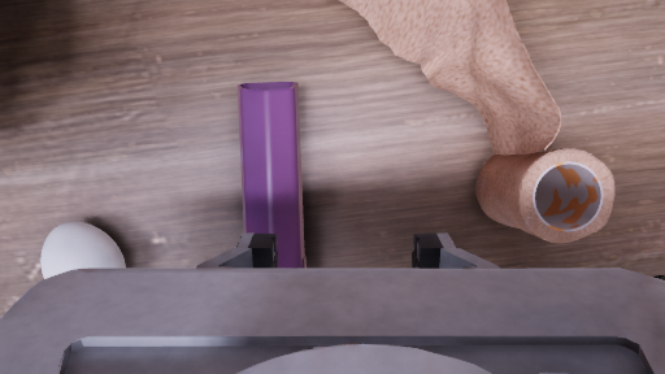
From where this photo was taken, how far away is the spot at pixel 507,46 (m)? Answer: 0.253 m, roughly.
Estimate the camera's range to the spot at pixel 209,213. [m] Answer: 0.319 m, roughly.
Tell me which of the purple case near 276,195 and the spot at pixel 92,291 is more distant from the lens. Answer: The purple case near 276,195 is farther.
The tan adhesive wrap near 509,90 closer than 0.34 m to the lens? (Y/N) Answer: Y
depth from camera for the spot at pixel 78,126
[m] Answer: Its depth is about 0.315 m.
